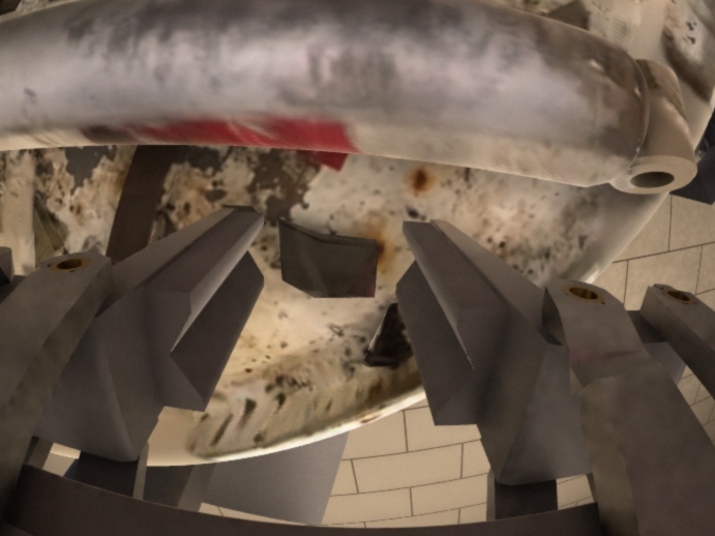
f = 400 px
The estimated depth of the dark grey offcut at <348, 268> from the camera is 11.5cm.
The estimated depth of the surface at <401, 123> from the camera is 7.2cm.
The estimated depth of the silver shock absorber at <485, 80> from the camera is 6.5cm.
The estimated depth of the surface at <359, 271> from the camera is 11.5cm.
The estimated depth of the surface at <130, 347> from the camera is 4.8cm.
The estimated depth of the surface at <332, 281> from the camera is 11.7cm.
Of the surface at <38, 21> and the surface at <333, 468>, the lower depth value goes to the surface at <38, 21>.
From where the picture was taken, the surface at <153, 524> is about 1.7cm away.
